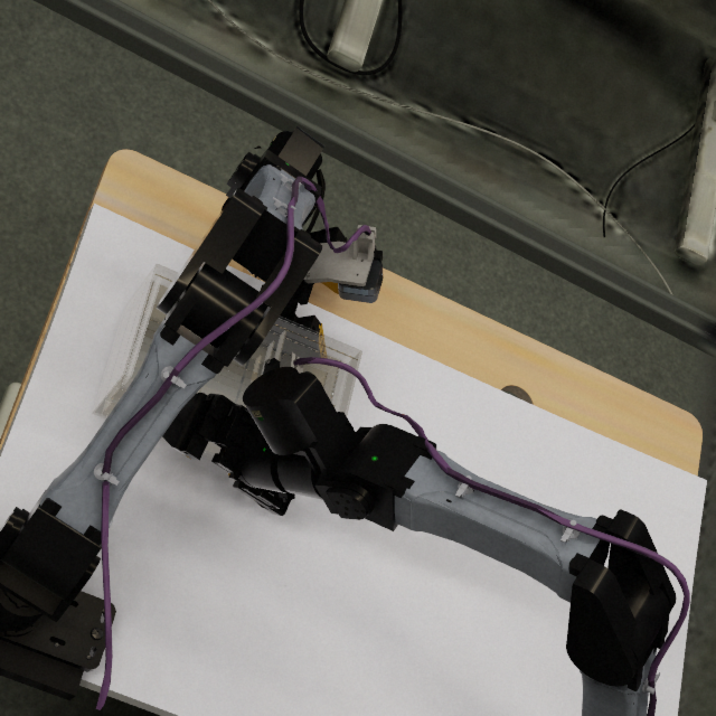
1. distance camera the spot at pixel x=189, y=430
About 1.60m
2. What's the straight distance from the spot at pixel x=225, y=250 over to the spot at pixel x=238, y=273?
About 0.41m
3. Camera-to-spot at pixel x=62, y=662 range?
About 1.58m
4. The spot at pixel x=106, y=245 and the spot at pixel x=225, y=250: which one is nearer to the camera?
The spot at pixel x=225, y=250
